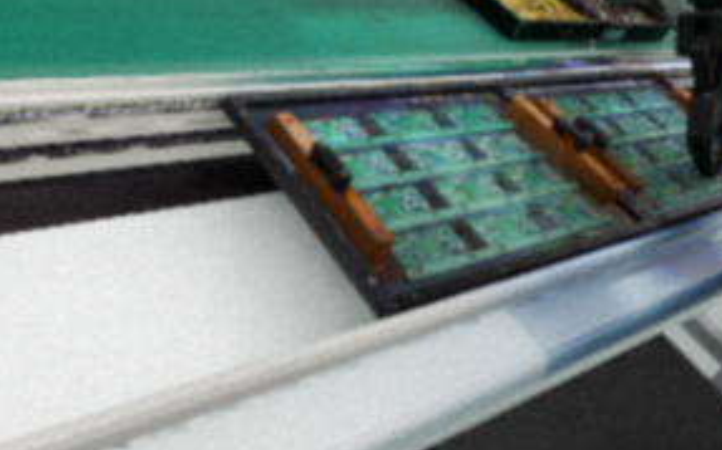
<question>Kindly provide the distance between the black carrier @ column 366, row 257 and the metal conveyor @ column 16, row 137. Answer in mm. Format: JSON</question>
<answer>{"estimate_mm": 250}</answer>
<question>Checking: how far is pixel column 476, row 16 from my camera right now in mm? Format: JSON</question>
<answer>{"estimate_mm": 927}</answer>
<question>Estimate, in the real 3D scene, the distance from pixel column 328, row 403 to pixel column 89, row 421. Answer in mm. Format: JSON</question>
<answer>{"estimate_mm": 123}</answer>
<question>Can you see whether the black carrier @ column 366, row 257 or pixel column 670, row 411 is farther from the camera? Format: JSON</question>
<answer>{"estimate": "pixel column 670, row 411"}</answer>
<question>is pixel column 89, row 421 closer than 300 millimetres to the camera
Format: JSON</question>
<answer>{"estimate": false}</answer>
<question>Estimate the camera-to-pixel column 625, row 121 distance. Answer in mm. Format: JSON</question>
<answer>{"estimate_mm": 853}</answer>
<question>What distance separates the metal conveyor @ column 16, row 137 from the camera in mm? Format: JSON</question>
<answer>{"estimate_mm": 533}</answer>
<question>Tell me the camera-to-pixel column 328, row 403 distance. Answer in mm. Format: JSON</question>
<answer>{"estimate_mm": 432}</answer>
